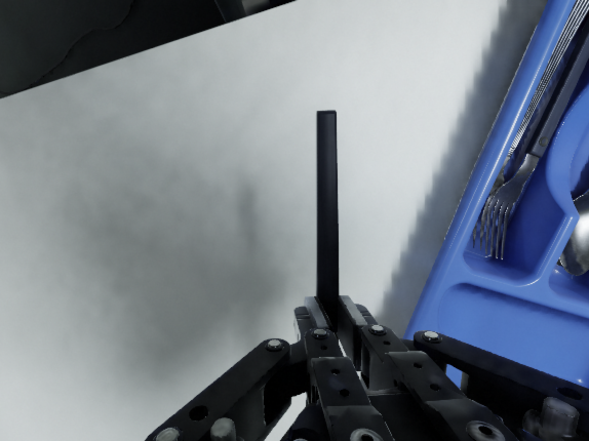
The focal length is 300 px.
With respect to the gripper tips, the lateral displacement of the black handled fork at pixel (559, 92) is 19 centimeters to the right.
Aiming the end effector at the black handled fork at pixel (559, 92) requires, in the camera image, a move up.
